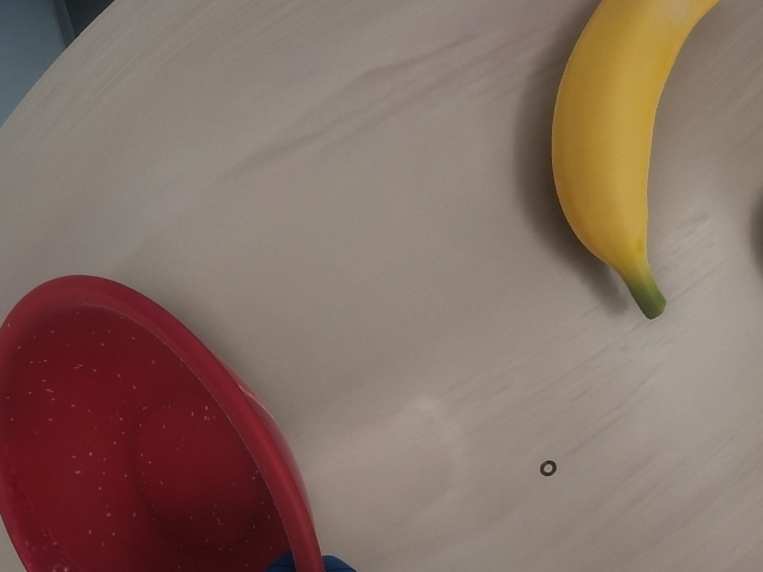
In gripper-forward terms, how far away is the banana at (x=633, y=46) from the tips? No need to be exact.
4 cm
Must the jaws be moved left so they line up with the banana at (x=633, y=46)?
no
